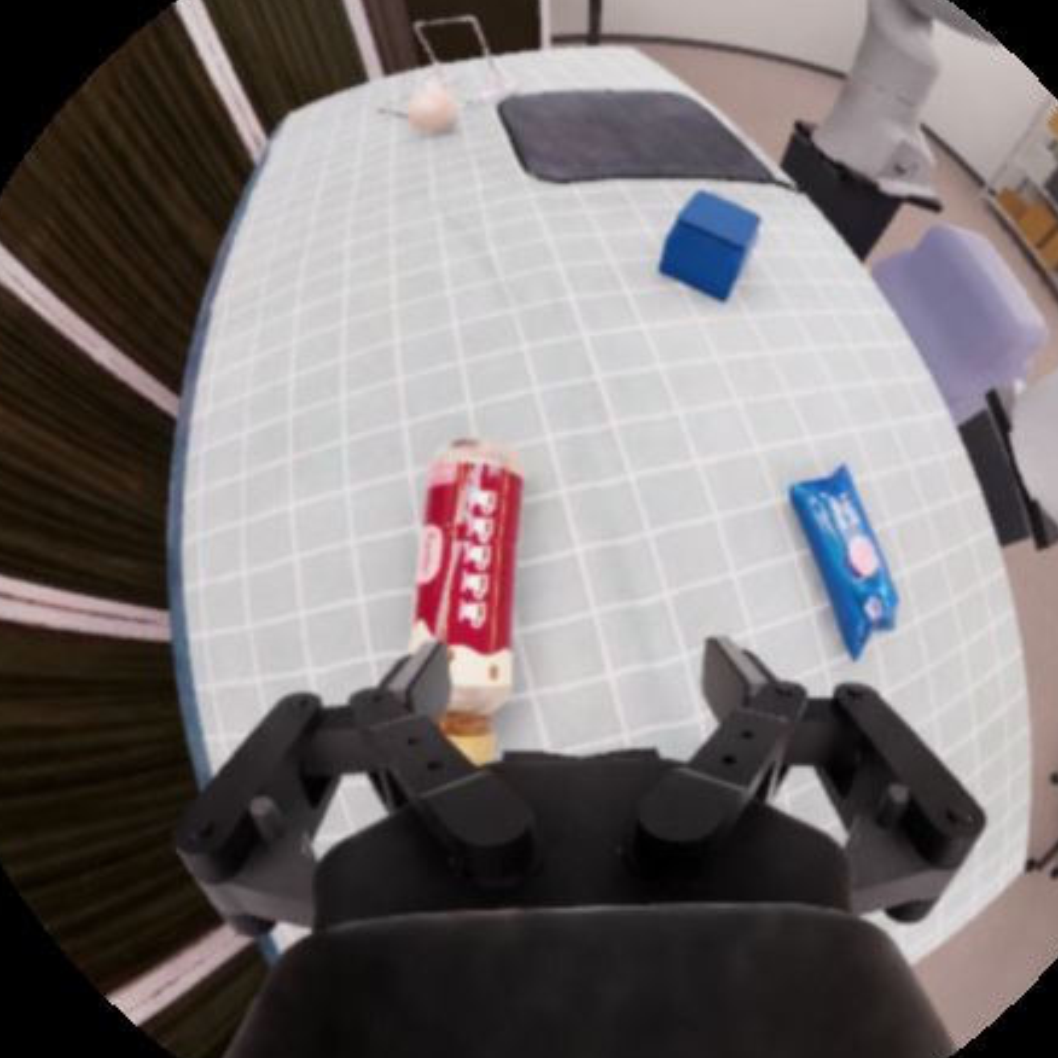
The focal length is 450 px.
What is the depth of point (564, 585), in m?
0.264
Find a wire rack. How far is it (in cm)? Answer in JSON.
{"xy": [498, 85], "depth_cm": 41.1}
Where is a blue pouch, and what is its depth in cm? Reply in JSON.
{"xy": [832, 535], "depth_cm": 24.1}
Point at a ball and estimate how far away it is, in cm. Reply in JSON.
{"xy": [440, 112], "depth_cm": 36.7}
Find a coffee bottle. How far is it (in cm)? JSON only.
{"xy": [472, 578], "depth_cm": 21.3}
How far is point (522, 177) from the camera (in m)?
0.362
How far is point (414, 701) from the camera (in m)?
0.107
